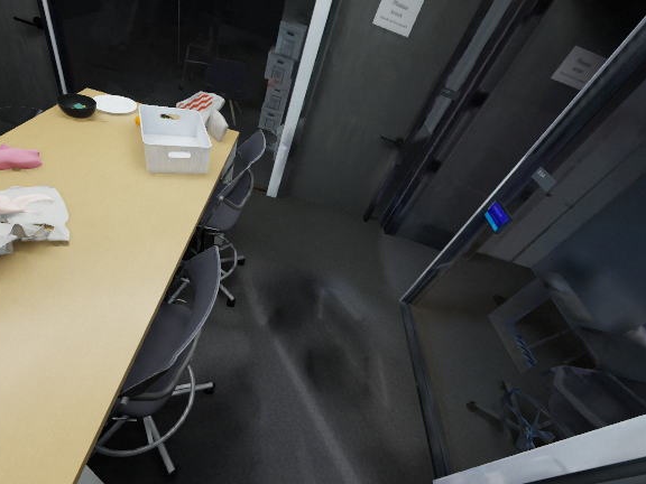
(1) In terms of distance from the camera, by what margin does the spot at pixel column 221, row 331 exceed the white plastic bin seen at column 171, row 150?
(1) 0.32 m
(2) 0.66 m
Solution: 2
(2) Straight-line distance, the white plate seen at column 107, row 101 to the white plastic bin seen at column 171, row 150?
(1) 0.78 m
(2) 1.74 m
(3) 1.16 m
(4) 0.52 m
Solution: 1
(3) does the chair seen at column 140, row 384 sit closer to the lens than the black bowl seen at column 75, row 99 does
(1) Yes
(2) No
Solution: 1
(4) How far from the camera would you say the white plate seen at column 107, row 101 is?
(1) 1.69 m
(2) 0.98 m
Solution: 1
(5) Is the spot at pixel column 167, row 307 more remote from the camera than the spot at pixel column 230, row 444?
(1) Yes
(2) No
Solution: 2
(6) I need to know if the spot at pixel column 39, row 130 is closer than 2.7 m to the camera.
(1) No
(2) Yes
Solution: 2
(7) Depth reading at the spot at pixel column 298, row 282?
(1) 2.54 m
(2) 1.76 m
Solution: 1
